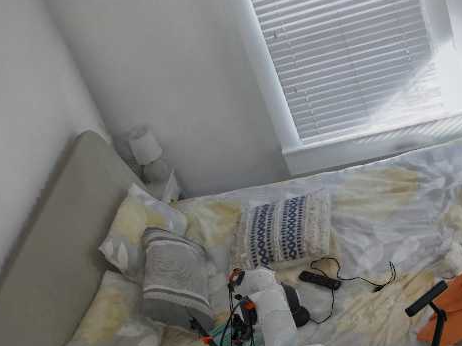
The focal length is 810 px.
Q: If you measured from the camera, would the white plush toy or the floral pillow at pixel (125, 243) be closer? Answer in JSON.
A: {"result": "white plush toy"}
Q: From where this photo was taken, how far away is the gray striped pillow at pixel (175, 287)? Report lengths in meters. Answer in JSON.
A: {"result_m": 3.59}
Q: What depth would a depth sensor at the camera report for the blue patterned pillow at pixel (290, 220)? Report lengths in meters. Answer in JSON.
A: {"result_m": 3.80}
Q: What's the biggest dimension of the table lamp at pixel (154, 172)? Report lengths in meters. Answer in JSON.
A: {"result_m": 0.33}
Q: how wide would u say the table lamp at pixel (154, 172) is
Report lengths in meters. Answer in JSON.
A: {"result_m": 0.16}
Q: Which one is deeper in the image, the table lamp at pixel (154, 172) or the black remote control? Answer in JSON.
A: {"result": "table lamp"}
